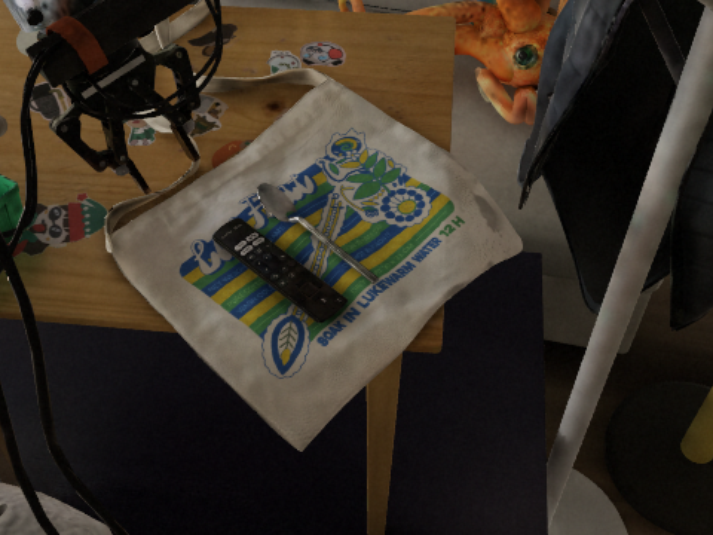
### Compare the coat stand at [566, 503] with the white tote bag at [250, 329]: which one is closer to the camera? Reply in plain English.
The white tote bag is nearer.

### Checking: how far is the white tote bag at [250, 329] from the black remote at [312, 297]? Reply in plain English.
My estimate is 0.065 m.

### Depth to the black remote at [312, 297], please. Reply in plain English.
That's 0.873 m.

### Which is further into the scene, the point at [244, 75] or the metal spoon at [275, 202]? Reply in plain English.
The point at [244, 75], it's more distant.

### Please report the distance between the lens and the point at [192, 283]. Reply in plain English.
The camera is 0.905 m from the point at [192, 283].

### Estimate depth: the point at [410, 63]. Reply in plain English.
Depth: 1.123 m.

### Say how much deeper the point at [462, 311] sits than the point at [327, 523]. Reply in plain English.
It's 0.235 m farther away.

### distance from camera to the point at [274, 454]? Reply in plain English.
That's 1.382 m.

